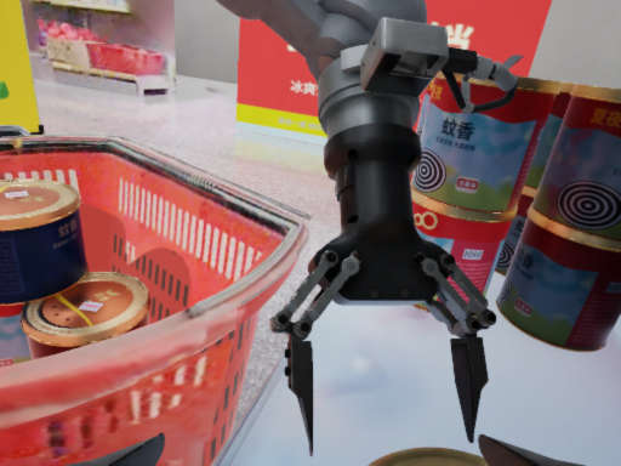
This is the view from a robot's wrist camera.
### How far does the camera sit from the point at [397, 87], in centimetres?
25.2 centimetres

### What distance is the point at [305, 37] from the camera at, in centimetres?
29.7 centimetres

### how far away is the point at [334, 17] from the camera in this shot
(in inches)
11.2 inches

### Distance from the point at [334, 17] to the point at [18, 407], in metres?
0.304 metres

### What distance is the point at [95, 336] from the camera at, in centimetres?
43.2 centimetres

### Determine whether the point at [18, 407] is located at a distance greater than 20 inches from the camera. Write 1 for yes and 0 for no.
0

